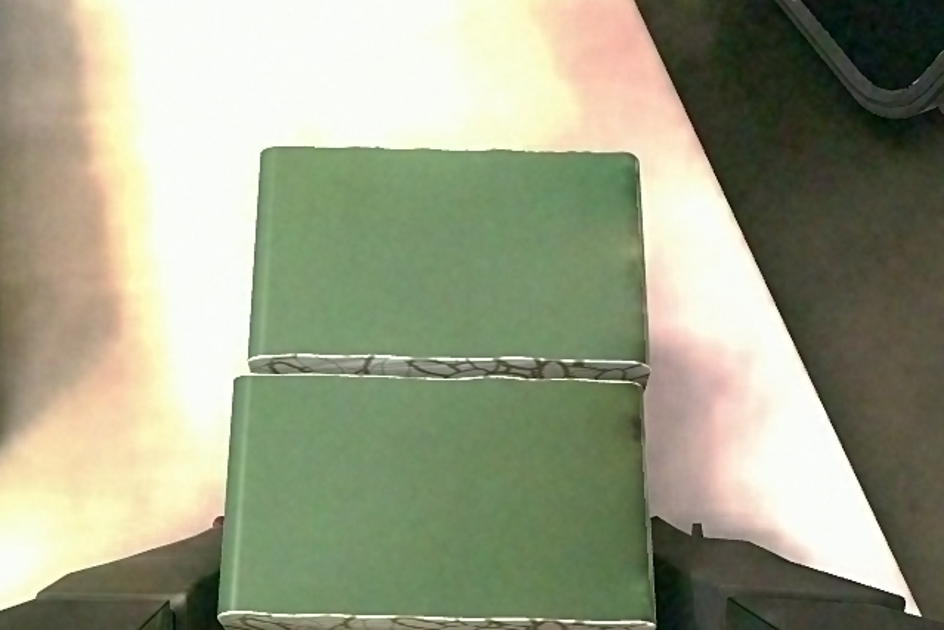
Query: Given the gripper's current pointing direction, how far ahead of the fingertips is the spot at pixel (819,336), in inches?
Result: 1.3 inches
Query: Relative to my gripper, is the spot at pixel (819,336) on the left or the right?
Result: right
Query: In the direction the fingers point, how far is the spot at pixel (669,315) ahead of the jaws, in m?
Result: 0.029 meters
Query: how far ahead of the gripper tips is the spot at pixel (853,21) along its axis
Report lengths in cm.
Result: 5.4 centimeters
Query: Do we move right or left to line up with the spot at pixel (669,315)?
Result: right
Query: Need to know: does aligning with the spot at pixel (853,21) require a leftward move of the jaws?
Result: no
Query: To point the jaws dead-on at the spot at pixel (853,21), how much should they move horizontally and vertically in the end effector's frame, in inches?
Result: right 2.1 inches and up 1.7 inches
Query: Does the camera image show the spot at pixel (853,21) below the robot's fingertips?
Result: no
